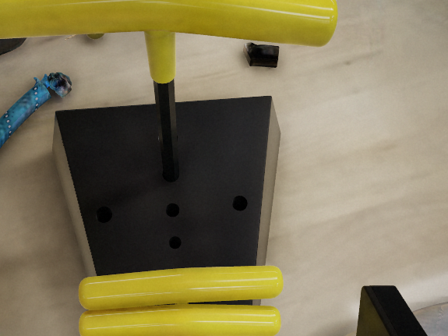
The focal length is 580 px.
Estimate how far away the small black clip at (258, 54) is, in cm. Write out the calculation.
Physical size ≈ 2.5 cm
Edges: (243, 53), (278, 56)
Size in pixels = √((278 - 243)² + (56 - 53)²) = 35 px
Depth = focal length × physical size / size in pixels = 580 × 2.5 / 35 = 41.4 cm
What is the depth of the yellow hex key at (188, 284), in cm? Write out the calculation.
Physical size ≈ 7.8 cm
Edges: (78, 292), (282, 279)
Size in pixels = √((282 - 78)² + (292 - 279)²) = 204 px
Depth = focal length × physical size / size in pixels = 580 × 7.8 / 204 = 22.2 cm
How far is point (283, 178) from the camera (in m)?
0.38
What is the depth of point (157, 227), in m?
0.33
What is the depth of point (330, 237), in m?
0.36
